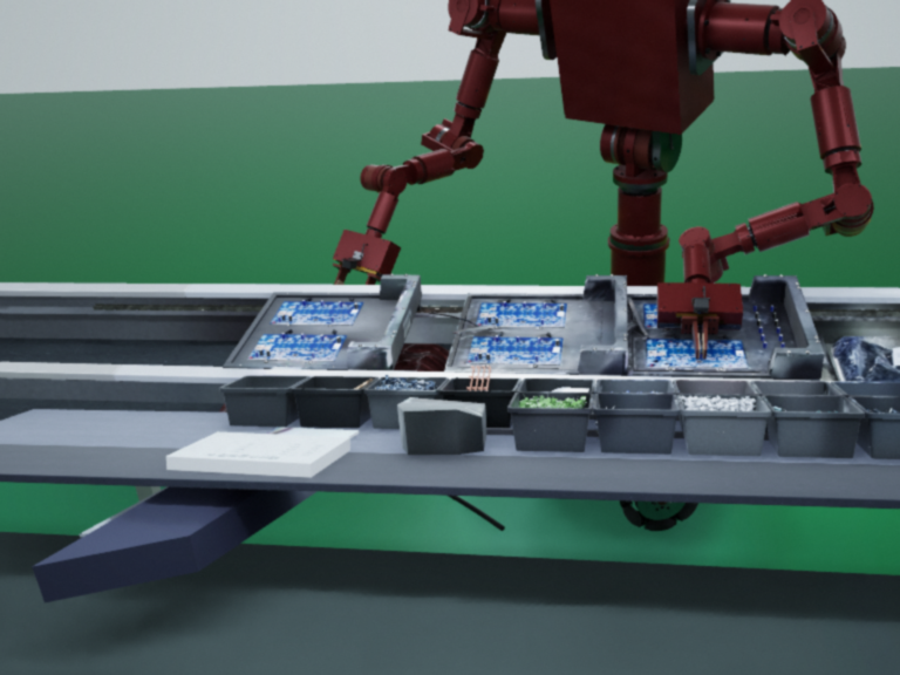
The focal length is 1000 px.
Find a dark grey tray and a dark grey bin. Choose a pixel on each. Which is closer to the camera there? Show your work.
Dark grey tray: pixel (591, 335), depth ≈ 178.2 cm
Dark grey bin: pixel (658, 422), depth ≈ 136.6 cm
Comparison: 136.6 < 178.2
Closer: dark grey bin
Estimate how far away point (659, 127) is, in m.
2.108
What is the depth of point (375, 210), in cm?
222.7
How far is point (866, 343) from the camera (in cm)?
184.4
